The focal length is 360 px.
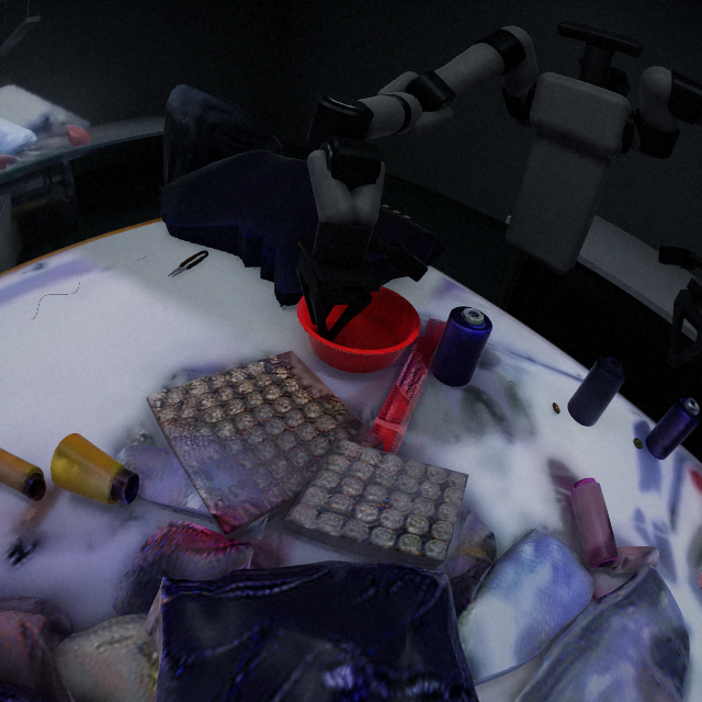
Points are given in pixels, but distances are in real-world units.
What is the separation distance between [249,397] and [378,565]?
0.22 metres

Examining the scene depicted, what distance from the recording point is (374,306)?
1.689 feet

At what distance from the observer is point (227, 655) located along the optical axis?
15.8 centimetres

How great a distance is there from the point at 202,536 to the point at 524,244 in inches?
30.92

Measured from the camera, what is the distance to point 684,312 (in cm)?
27.3

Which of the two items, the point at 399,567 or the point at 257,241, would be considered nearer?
the point at 399,567

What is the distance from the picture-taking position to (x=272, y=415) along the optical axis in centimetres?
35.7

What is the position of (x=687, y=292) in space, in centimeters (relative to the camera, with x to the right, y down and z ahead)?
(36.8, -6.4, 26.8)

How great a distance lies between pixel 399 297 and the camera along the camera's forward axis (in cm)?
48.8

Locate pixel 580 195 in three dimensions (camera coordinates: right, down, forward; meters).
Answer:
(0.457, -0.309, 0.569)

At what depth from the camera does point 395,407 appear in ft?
1.31

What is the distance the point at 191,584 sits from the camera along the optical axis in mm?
200

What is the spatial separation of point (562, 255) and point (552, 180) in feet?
0.52

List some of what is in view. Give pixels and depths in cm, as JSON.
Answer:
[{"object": "large yellow thread cone", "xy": [79, 472], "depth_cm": 23.5}]

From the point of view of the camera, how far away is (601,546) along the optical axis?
249 millimetres

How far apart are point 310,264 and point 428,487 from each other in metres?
0.25

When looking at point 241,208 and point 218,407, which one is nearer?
point 218,407

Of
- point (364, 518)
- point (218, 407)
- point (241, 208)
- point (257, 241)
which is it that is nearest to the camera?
point (364, 518)
